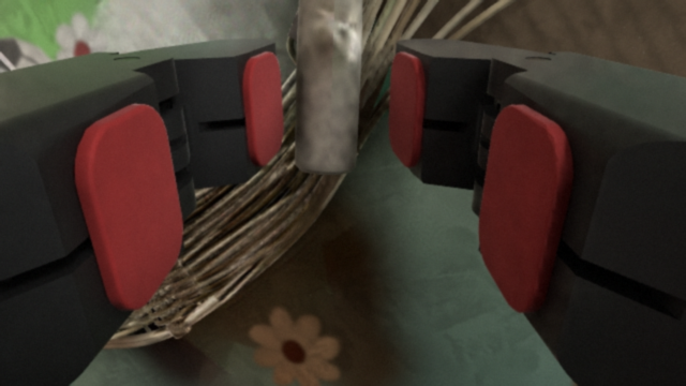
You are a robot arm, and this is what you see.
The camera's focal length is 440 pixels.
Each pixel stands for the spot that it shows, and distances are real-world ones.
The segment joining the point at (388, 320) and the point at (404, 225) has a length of 5 centimeters.
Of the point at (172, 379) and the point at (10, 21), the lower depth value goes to the point at (10, 21).
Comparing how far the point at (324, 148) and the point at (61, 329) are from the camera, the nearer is the point at (61, 329).
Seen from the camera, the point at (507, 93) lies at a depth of 8 centimeters.
